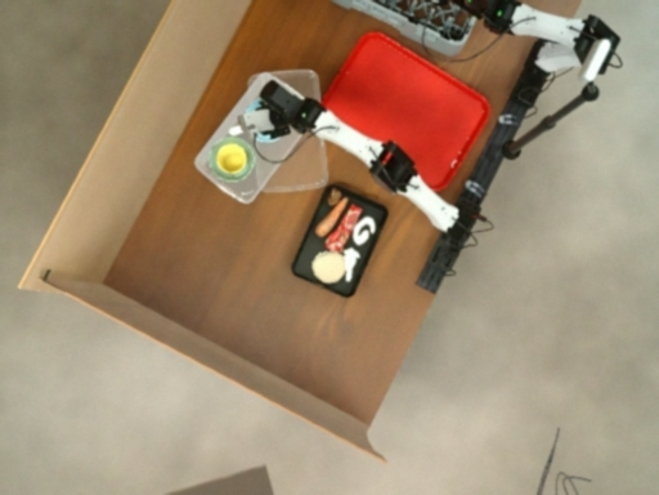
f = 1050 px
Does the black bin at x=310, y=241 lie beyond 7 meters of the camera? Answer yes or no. no
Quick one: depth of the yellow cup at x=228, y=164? 2.82 meters
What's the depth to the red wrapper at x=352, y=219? 2.82 meters
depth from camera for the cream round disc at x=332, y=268 2.83 meters
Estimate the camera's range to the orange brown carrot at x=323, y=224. 2.80 meters
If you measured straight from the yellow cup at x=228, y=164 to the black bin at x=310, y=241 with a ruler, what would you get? 0.30 meters
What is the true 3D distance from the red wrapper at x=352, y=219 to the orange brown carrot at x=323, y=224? 0.08 meters
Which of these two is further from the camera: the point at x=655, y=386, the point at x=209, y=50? the point at x=655, y=386
